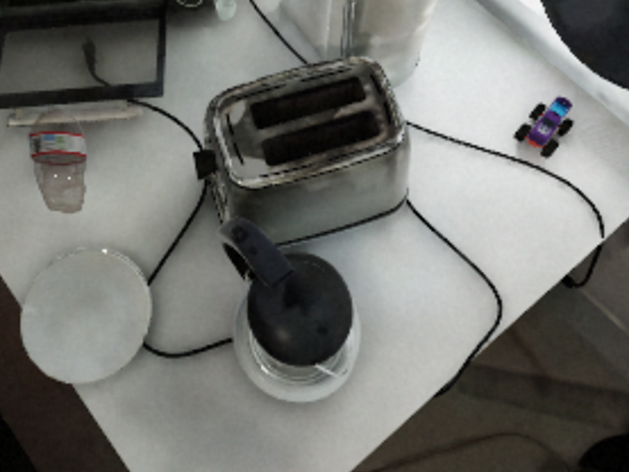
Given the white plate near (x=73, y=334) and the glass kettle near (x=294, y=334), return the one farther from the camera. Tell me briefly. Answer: Probably the white plate.
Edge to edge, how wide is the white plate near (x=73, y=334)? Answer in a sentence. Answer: I'd put it at 0.170 m.
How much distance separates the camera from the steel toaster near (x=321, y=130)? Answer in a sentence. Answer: I'd estimate 0.841 m.
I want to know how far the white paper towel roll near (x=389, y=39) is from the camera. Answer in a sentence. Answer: Its depth is about 0.888 m.
